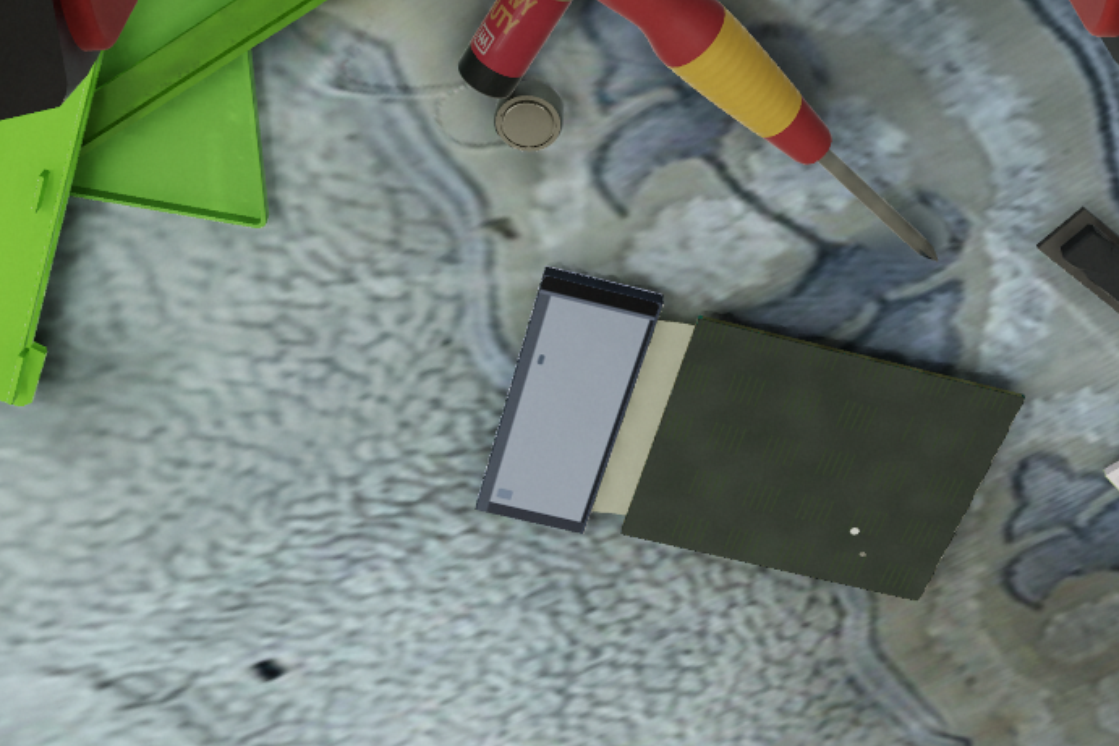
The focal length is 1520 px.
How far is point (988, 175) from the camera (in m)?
0.267
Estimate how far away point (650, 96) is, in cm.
25.8
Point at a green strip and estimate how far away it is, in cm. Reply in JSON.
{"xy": [195, 62], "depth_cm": 24.7}
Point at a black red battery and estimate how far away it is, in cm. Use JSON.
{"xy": [533, 5], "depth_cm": 23.7}
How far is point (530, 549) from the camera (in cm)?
31.4
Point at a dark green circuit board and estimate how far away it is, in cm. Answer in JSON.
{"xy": [910, 444], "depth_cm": 29.2}
